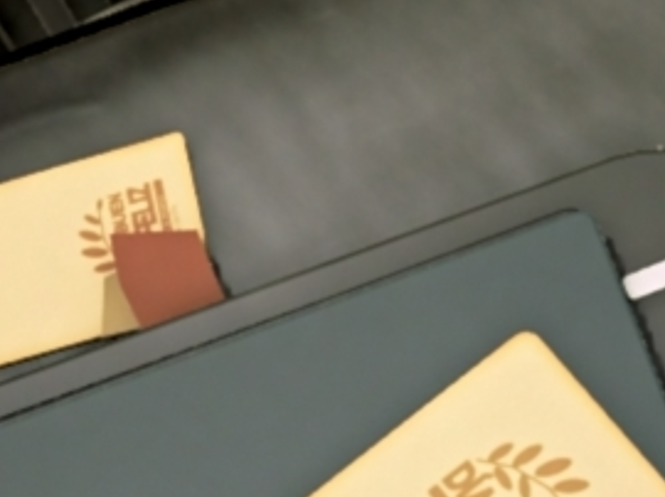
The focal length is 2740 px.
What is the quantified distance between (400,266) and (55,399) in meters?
0.11

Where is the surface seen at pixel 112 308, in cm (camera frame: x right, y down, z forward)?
(-7.0, 1.9, 86.9)

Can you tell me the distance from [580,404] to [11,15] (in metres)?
0.57

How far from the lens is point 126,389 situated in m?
0.83

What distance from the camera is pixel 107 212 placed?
2.915ft

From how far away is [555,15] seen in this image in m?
0.89

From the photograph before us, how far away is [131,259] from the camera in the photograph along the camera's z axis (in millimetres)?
867

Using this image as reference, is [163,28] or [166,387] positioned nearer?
[166,387]

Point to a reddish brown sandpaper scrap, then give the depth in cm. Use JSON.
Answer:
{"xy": [153, 284], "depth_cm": 86.1}

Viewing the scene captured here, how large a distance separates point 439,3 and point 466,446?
6.84 inches

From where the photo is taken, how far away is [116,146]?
902 mm

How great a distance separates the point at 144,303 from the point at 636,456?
169mm

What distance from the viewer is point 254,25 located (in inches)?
35.83

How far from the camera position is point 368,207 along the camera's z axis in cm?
87.4

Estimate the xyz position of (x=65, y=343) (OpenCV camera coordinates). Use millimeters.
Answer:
(-84, 30, 872)

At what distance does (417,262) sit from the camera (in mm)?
842
